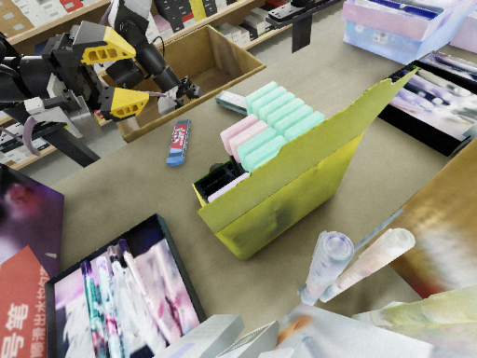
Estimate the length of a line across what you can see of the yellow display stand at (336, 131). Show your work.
Real size ≈ 16.8 cm
Edges: (209, 227), (412, 76)
Size in the image = √((412 - 209)² + (227 - 76)²) = 253 px
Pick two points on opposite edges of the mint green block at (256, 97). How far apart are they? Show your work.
Real size ≈ 4.6 cm
Edges: (246, 108), (272, 81)
Size in the image = √((272 - 246)² + (108 - 81)²) = 37 px
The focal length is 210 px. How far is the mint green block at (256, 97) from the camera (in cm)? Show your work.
Distance from the camera = focal length × real size / size in the image = 210 × 4.6 / 37 = 26.1 cm
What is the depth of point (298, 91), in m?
0.42
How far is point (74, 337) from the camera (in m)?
0.25
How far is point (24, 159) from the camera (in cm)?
167.5
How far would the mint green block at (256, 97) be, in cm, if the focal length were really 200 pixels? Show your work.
Distance from the camera = focal length × real size / size in the image = 200 × 4.6 / 37 = 24.9 cm
